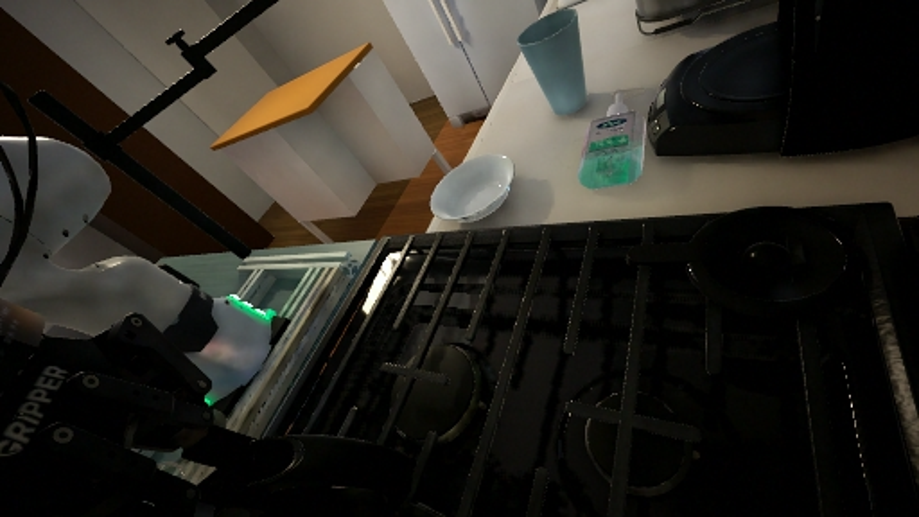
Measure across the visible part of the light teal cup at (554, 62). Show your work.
True span ≈ 7.7 cm
Opposite edges: (529, 66), (583, 59)
Span in the image = √((583 − 529)² + (66 − 59)²) = 54 px
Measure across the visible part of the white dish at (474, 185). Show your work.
True span ≈ 13.2 cm
Opposite edges: (432, 210), (514, 169)
Span in the image = √((514 − 432)² + (210 − 169)²) = 92 px
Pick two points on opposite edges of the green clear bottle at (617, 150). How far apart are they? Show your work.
True span ≈ 7.0 cm
Opposite edges: (583, 148), (644, 152)
Span in the image = √((644 − 583)² + (152 − 148)²) = 61 px
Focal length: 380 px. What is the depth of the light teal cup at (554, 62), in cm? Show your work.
Depth = focal length × true span / span in the image = 380 × 7.7 / 54 = 54.2 cm
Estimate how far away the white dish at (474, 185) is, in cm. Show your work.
Depth = focal length × true span / span in the image = 380 × 13.2 / 92 = 54.5 cm
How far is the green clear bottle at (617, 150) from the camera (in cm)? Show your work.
Depth = focal length × true span / span in the image = 380 × 7.0 / 61 = 43.6 cm
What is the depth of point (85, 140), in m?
0.760
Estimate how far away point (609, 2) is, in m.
0.805
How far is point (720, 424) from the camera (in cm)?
28.6
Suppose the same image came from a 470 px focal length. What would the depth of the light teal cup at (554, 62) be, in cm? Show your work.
Depth = focal length × true span / span in the image = 470 × 7.7 / 54 = 67.0 cm
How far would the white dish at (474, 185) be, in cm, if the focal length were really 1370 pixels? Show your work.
Depth = focal length × true span / span in the image = 1370 × 13.2 / 92 = 196.6 cm
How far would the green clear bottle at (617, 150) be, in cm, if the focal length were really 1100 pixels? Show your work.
Depth = focal length × true span / span in the image = 1100 × 7.0 / 61 = 126.2 cm
